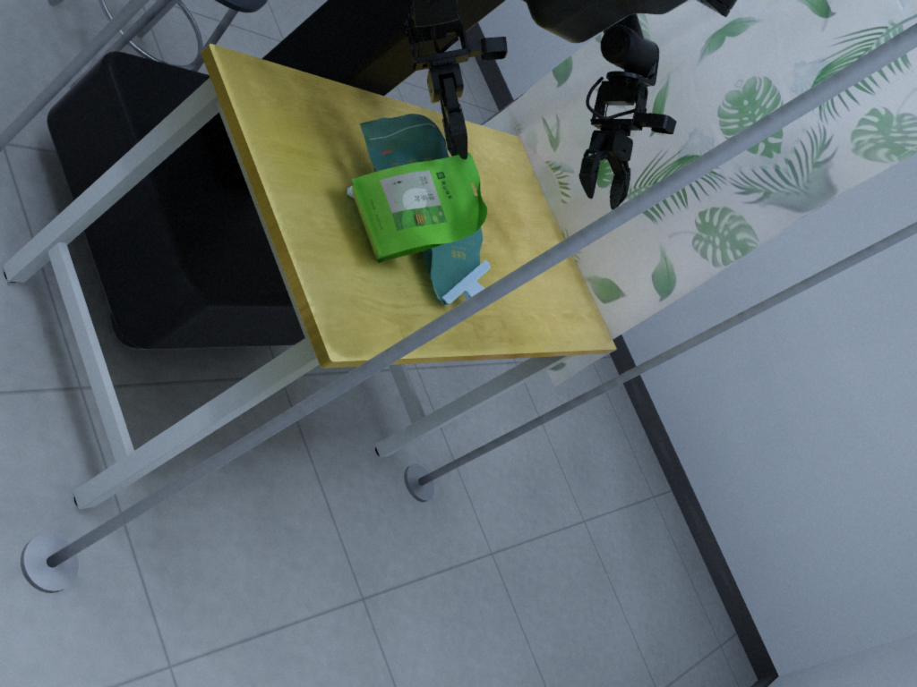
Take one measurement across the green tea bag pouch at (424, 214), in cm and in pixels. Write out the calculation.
Physical size ≈ 15.5 cm
Endpoints: (410, 163), (433, 247)
Size in pixels = √((433 − 410)² + (247 − 163)²) = 87 px
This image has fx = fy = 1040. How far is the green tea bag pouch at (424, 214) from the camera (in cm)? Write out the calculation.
Distance = focal length × physical size / size in pixels = 1040 × 15.5 / 87 = 185.3 cm
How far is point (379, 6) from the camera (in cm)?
204.6
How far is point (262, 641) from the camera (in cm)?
222.6
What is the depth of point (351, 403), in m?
2.837
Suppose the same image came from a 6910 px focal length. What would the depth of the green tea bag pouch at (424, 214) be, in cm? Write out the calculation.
Distance = focal length × physical size / size in pixels = 6910 × 15.5 / 87 = 1231.1 cm
